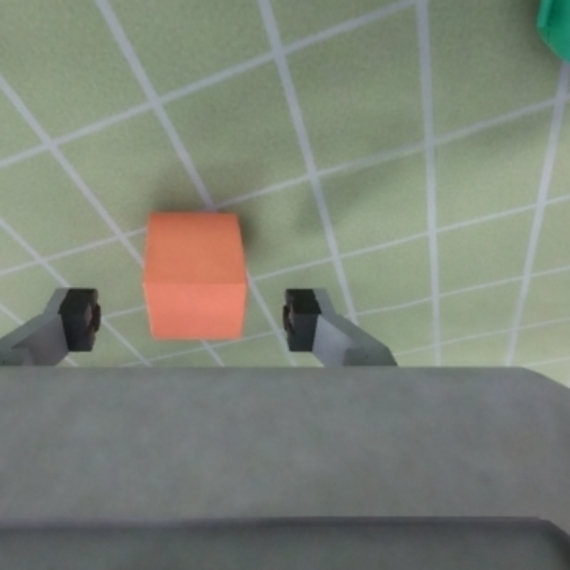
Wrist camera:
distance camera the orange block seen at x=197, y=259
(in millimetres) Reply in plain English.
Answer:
From the viewpoint of this photo, the orange block seen at x=197, y=259 is 141 millimetres away.
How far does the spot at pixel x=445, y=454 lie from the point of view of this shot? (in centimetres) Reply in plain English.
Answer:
Seen from the camera, the spot at pixel x=445, y=454 lies at a depth of 10.3 centimetres.
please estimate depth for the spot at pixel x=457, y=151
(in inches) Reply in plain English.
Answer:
Seen from the camera, the spot at pixel x=457, y=151 lies at a depth of 6.0 inches.
